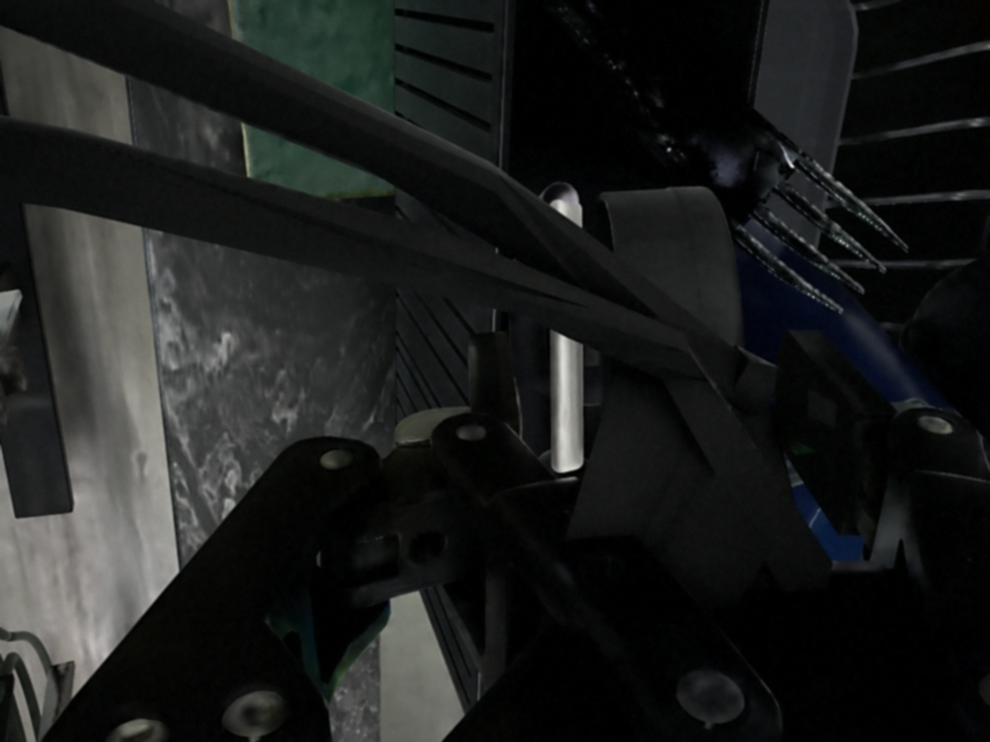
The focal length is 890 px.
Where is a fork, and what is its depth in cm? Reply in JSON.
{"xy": [701, 150], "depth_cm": 20.1}
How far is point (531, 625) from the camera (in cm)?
10.5
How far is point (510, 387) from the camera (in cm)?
14.2
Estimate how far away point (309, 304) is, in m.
0.351
